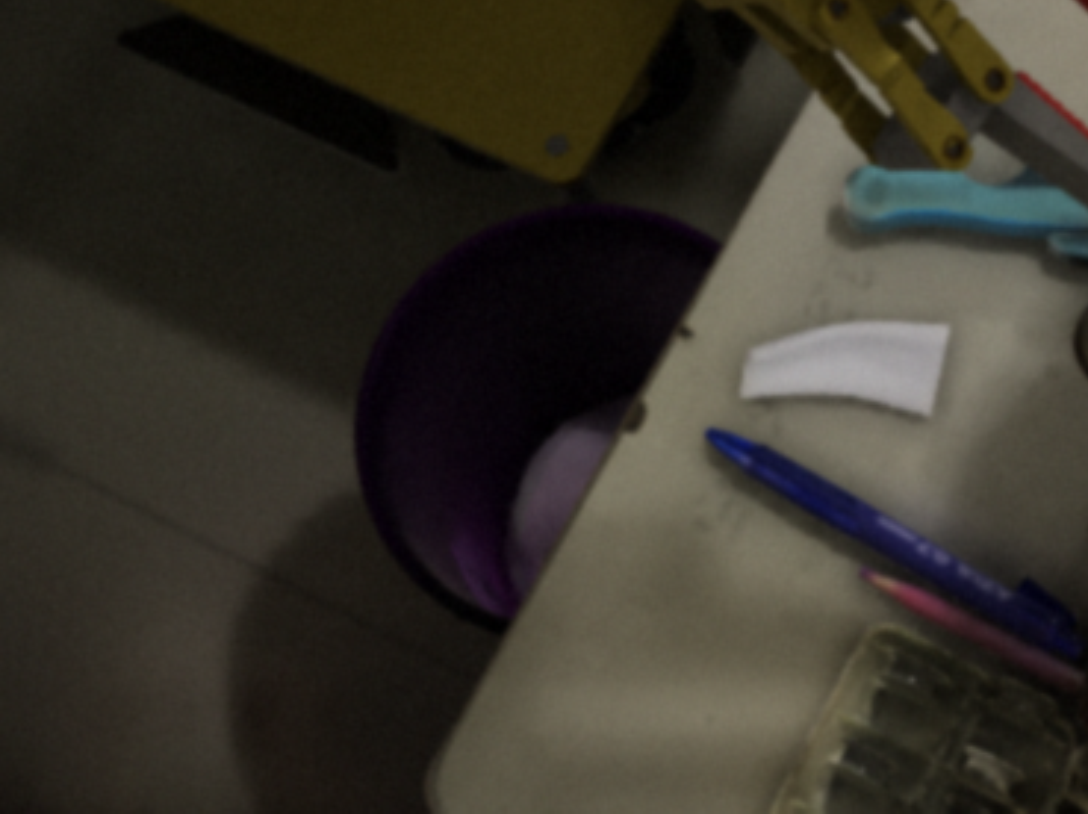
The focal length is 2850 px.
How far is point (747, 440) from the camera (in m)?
0.907
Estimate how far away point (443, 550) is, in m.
1.593
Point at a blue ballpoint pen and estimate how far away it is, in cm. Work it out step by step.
Position in the image: (862, 523)
Opposite edges: (715, 427), (1085, 642)
Apparent size = √((1085 - 715)² + (642 - 427)²) = 428 px
Physical size ≈ 13.7 cm
Distance from the camera = focal length × physical size / apparent size = 2850 × 13.7 / 428 = 91.2 cm
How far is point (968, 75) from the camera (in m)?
0.670
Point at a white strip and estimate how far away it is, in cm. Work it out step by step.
Position in the image: (912, 361)
Opposite edges: (746, 351), (939, 370)
Apparent size = √((939 - 746)² + (370 - 351)²) = 194 px
Physical size ≈ 6.3 cm
Distance from the camera = focal length × physical size / apparent size = 2850 × 6.3 / 194 = 92.6 cm
